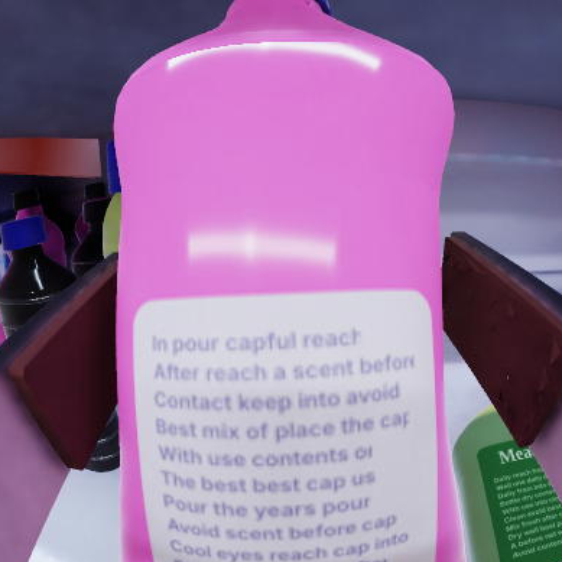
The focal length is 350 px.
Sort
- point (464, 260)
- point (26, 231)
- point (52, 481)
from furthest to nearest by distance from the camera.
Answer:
point (26, 231), point (464, 260), point (52, 481)

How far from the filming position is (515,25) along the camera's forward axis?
0.14 m

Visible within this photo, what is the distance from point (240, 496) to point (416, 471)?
2.6 centimetres

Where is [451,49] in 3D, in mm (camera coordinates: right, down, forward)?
(133, -180, 204)

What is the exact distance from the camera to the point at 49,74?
0.18m

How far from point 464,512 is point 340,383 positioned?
18.0 centimetres

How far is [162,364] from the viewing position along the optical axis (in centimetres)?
4.6

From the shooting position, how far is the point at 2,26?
3.83 inches

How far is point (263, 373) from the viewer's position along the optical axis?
0.146 feet

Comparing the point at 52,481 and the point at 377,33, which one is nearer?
the point at 52,481

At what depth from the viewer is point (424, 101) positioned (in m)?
0.05

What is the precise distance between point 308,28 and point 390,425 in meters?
0.08

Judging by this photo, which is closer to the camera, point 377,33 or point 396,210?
point 396,210

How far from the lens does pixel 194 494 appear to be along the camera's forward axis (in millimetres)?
42

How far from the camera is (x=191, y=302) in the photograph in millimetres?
47

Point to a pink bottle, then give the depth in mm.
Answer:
[308, 403], 44 mm

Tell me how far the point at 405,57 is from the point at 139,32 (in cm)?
18.2

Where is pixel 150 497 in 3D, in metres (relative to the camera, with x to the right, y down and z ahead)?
(-0.020, 0.033, 0.043)
